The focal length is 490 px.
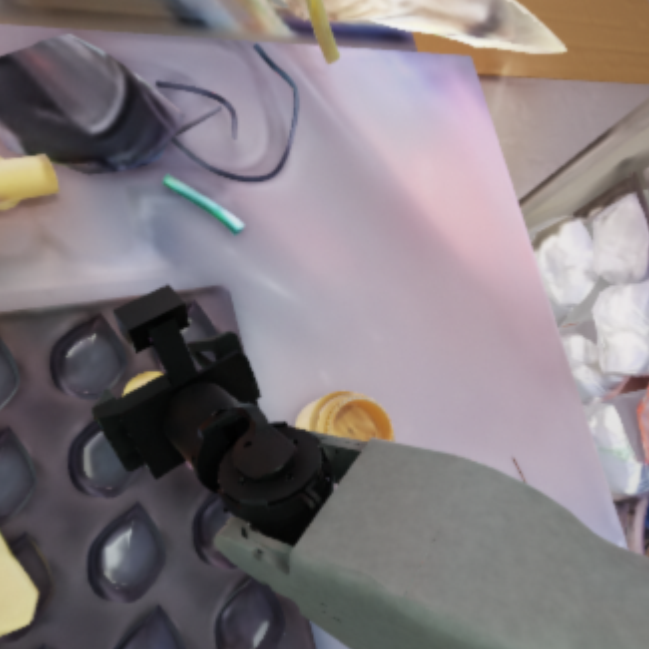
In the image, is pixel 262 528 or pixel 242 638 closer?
pixel 262 528

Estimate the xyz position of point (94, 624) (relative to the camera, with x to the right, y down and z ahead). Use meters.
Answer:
(-0.209, 0.272, 0.410)

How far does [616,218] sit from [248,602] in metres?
1.282

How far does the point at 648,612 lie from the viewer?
0.179 metres

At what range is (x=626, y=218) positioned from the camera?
1.279 m

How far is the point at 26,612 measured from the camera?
0.386m

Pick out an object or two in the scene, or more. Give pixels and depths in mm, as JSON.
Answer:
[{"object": "green rod", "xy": [212, 210], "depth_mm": 604}]

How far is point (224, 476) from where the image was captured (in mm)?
274

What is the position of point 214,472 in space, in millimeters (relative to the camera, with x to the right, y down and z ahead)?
(-76, 102, 323)

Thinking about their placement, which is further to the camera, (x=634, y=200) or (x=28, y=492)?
(x=634, y=200)

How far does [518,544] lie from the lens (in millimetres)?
208

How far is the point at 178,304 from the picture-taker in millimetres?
333

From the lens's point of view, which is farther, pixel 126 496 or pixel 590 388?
pixel 590 388

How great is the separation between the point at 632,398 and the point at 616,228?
470 mm

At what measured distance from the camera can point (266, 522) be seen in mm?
255

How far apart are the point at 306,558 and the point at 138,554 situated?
0.318 m

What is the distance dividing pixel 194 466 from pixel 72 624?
0.238m

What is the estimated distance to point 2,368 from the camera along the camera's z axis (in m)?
0.473
